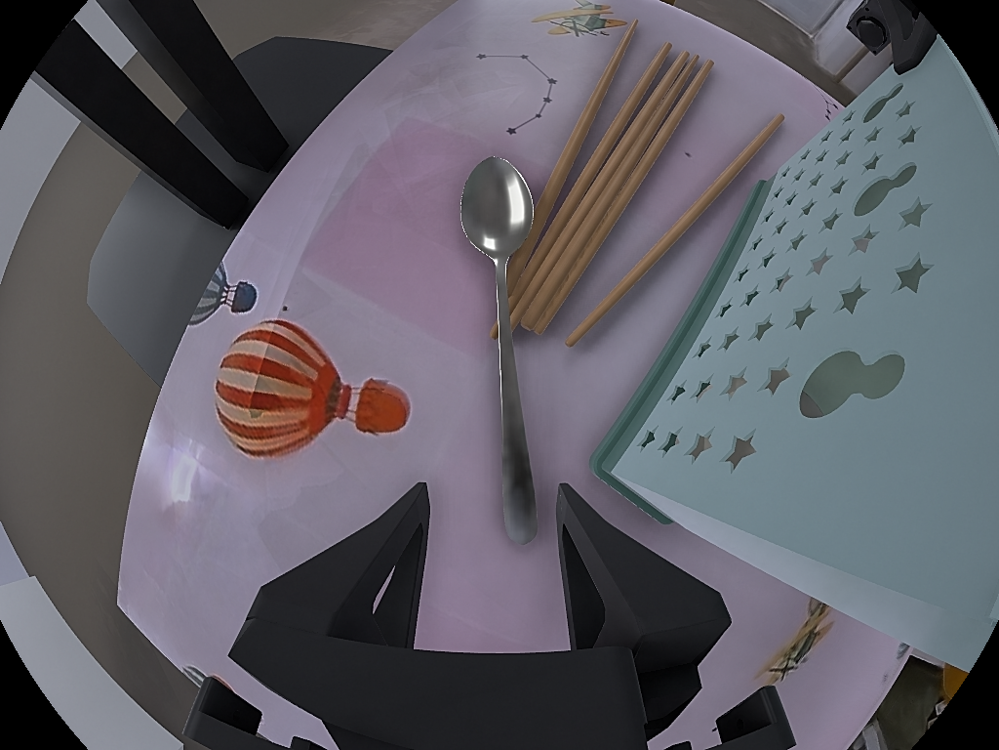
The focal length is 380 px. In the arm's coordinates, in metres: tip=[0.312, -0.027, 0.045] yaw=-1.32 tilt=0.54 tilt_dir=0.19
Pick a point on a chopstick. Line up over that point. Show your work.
Chopstick: at (548, 192)
Spot straight below the gripper: (491, 486)
Error right in the picture ≈ 0.025 m
Error up in the picture ≈ 0.126 m
Picture right, in the arm's axes = (cos(yaw), sin(yaw)) = (cos(-1.32), sin(-1.32)) = (0.248, -0.969)
Picture up, in the arm's axes = (-sin(yaw), cos(yaw)) = (0.969, 0.248)
Move = error right × picture right + error up × picture up = 0.025 × (0.248, -0.969) + 0.126 × (0.969, 0.248) = (0.128, 0.007) m
New position = tip + move = (0.312, -0.027) + (0.128, 0.007) = (0.440, -0.020) m
Length of the move = √(0.128² + 0.007²) = 0.128 m
Lined up before the move (within 0.02 m)? 0.128 ≥ 0.02, so no
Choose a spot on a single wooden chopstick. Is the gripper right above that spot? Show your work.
Single wooden chopstick: at (669, 235)
Spot straight below the gripper: (491, 486)
Error right in the picture ≈ 0.082 m
Error up in the picture ≈ 0.109 m
Picture right, in the arm's axes = (cos(yaw), sin(yaw)) = (cos(-1.32), sin(-1.32)) = (0.248, -0.969)
Picture up, in the arm's axes = (-sin(yaw), cos(yaw)) = (0.969, 0.248)
Move = error right × picture right + error up × picture up = 0.082 × (0.248, -0.969) + 0.109 × (0.969, 0.248) = (0.126, -0.052) m
New position = tip + move = (0.312, -0.027) + (0.126, -0.052) = (0.438, -0.079) m
Length of the move = √(0.126² + (-0.052)²) = 0.136 m
Lined up (within 0.02 m)? 0.136 ≥ 0.02, so no
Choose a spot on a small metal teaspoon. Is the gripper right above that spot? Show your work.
Small metal teaspoon: at (509, 195)
Spot straight below the gripper: (491, 486)
Error right in the picture ≈ 0.008 m
Error up in the picture ≈ 0.124 m
Picture right, in the arm's axes = (cos(yaw), sin(yaw)) = (cos(-1.32), sin(-1.32)) = (0.248, -0.969)
Picture up, in the arm's axes = (-sin(yaw), cos(yaw)) = (0.969, 0.248)
Move = error right × picture right + error up × picture up = 0.008 × (0.248, -0.969) + 0.124 × (0.969, 0.248) = (0.122, 0.023) m
New position = tip + move = (0.312, -0.027) + (0.122, 0.023) = (0.434, -0.004) m
Length of the move = √(0.122² + 0.023²) = 0.124 m
Lined up (within 0.02 m)? 0.124 ≥ 0.02, so no
